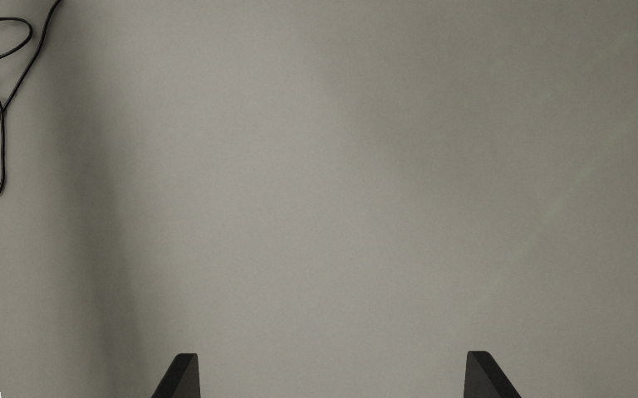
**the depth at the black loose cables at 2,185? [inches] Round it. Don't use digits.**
Twenty-two inches.

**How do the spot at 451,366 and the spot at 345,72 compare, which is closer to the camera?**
The spot at 451,366.

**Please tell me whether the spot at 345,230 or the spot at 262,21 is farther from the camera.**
The spot at 262,21.

